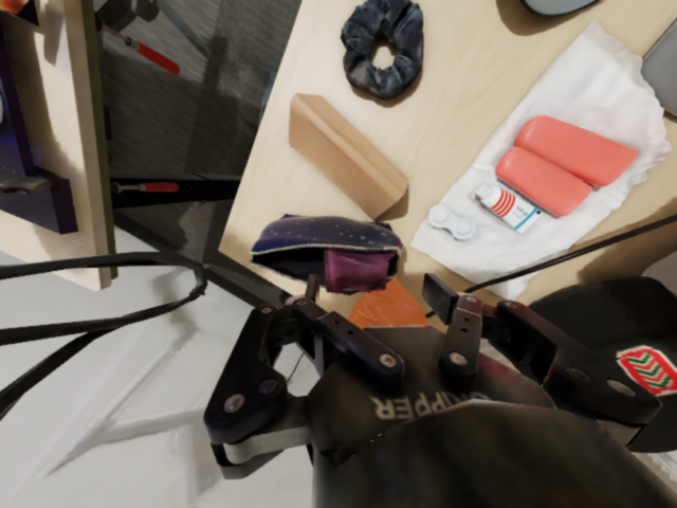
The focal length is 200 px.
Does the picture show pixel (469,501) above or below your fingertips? In the picture, pixel (469,501) is below the fingertips.
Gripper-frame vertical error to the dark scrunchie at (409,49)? Move 21.6 cm up.
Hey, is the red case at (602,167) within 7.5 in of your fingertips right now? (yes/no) No.
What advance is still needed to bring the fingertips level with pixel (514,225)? Around 9.9 cm forward.
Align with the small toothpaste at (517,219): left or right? My answer: right.
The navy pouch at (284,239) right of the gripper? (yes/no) No.
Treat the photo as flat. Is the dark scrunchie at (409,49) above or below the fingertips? The dark scrunchie at (409,49) appears above the fingertips in the photo.
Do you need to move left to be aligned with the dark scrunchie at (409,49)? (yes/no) No.
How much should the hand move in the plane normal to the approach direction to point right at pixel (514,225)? Move the gripper 21.5 cm right and 2.5 cm up.
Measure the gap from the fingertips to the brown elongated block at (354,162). 13.6 cm in a straight line.
